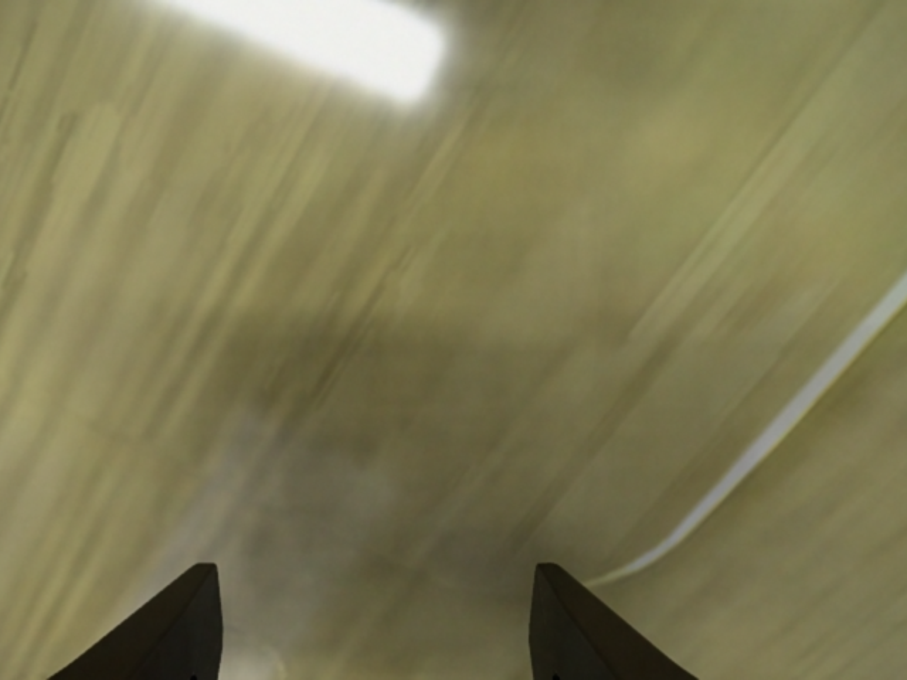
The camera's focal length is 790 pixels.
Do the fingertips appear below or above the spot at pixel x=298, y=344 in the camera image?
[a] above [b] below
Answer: [b] below
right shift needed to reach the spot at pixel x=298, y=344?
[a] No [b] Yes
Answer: [a] No
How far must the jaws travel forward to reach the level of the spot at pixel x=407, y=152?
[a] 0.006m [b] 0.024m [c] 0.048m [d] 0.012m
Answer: [b] 0.024m
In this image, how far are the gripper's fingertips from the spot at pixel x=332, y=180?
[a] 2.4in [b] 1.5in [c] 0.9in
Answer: [a] 2.4in
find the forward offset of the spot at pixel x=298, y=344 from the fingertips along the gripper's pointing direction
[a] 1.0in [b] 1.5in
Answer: [a] 1.0in
